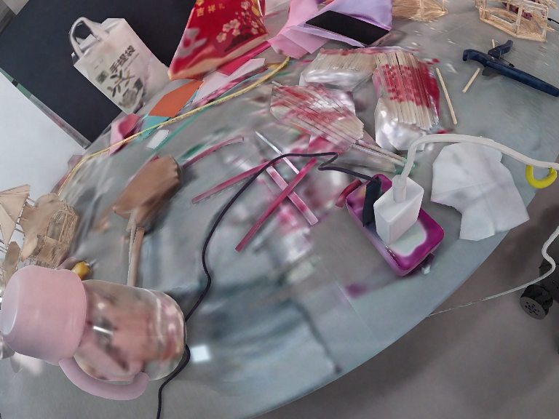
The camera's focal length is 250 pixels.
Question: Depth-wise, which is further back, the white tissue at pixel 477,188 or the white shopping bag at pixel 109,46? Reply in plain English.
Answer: Looks like the white shopping bag.

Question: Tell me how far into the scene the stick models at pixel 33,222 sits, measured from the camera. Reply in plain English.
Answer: The depth is 0.417 m.

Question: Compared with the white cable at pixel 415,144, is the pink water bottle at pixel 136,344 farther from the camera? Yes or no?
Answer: Yes

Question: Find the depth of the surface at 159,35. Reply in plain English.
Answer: It's 0.651 m away.

